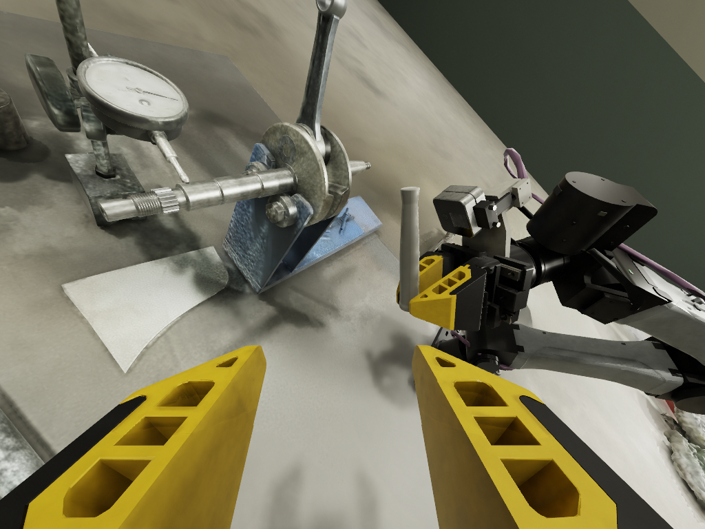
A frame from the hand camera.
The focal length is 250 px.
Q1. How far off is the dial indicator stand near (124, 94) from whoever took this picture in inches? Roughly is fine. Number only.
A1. 7

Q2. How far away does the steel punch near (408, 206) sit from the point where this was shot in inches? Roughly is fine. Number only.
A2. 8

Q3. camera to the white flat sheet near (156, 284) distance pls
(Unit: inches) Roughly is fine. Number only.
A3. 12

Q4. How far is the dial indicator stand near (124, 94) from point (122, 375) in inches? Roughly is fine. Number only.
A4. 10

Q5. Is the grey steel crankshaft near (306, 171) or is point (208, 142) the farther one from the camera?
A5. point (208, 142)

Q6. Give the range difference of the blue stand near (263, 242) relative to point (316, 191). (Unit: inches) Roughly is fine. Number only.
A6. 3

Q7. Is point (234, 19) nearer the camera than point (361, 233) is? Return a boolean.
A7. False

